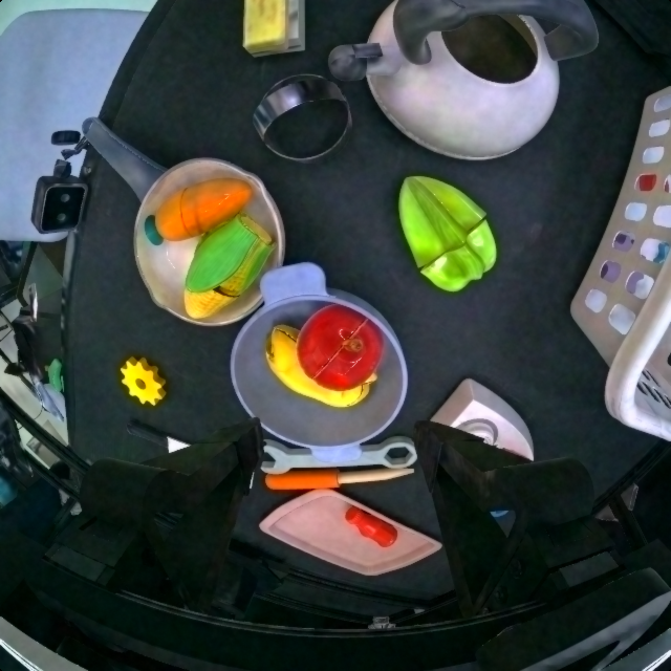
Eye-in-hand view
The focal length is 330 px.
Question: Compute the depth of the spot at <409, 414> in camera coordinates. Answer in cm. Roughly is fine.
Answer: Approximately 28 cm.

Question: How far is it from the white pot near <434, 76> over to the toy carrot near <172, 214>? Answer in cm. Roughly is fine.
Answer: About 17 cm apart.

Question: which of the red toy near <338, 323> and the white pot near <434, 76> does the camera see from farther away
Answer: It would be the red toy.

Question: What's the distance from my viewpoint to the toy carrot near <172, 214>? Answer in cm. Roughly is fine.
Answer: It's about 18 cm away.

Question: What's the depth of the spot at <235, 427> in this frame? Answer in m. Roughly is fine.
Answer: 0.11 m, roughly.

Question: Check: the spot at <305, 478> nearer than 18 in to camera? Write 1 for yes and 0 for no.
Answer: 1

